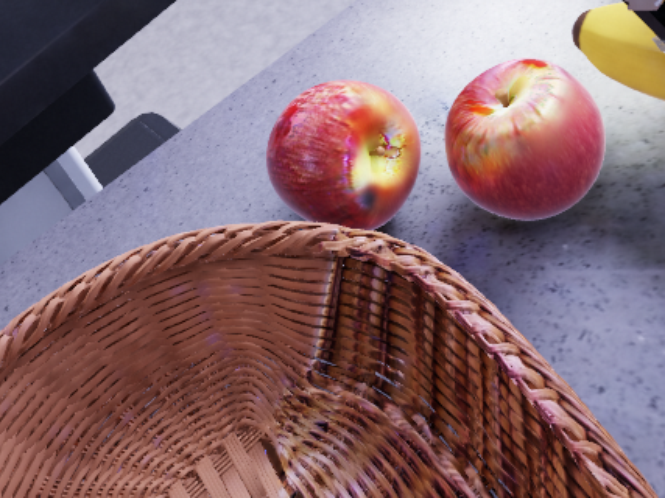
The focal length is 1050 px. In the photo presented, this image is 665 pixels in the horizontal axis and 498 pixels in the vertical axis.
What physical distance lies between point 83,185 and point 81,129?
0.20m

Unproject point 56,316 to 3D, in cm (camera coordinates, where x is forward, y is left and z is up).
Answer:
(47.5, 12.4, -3.1)

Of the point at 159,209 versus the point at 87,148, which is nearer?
the point at 159,209

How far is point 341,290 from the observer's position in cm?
47.1

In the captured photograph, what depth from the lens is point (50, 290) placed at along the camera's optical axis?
57.5 centimetres

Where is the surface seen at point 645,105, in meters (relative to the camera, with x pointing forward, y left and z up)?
(0.546, -0.164, 0.075)

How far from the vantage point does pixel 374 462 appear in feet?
1.53

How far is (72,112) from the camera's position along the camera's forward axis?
800mm

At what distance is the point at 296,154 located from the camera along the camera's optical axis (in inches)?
19.51

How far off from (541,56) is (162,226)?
231mm

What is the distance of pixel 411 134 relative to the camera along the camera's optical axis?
0.52m

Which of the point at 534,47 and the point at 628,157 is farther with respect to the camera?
the point at 534,47

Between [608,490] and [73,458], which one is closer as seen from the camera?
[608,490]

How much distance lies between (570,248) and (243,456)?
0.18m

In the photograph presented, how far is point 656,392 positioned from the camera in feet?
1.50

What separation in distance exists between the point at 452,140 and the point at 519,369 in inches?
5.38

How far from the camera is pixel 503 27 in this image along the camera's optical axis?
0.60m

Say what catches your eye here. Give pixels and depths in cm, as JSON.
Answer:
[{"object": "red apple", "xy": [351, 157], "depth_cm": 49.3}]
